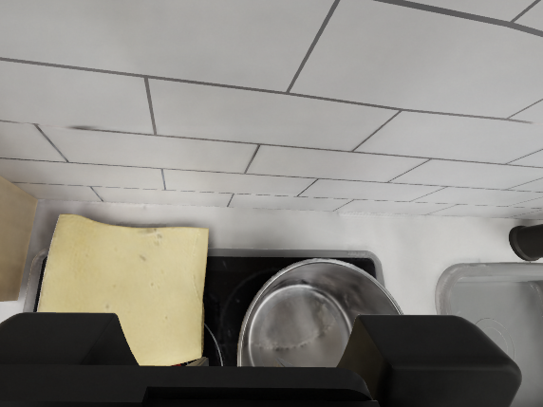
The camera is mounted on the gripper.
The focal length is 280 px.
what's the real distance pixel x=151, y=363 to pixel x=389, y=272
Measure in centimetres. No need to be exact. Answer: approximately 21 centimetres
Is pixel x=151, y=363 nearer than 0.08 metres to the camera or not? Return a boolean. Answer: false
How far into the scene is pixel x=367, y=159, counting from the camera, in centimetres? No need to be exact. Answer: approximately 16 centimetres
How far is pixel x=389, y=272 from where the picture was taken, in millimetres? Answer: approximately 268 millimetres
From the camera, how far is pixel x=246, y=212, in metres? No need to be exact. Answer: approximately 0.24 metres
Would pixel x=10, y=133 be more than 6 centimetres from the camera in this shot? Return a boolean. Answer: true
